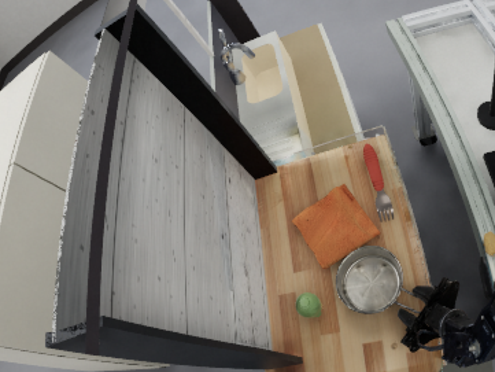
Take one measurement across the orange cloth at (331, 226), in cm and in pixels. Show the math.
Physical size ≈ 10.2 cm
Endpoints: (307, 244), (361, 207)
Size in pixels = √((361 − 307)² + (244 − 207)²) = 65 px
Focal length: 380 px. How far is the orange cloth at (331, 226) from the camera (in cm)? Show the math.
Distance = focal length × physical size ÷ size in pixels = 380 × 10.2 ÷ 65 = 59.6 cm
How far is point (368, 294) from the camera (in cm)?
51.3
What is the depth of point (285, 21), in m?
1.516
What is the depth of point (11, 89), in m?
1.020
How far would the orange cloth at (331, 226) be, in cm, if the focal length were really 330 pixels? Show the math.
Distance = focal length × physical size ÷ size in pixels = 330 × 10.2 ÷ 65 = 51.8 cm
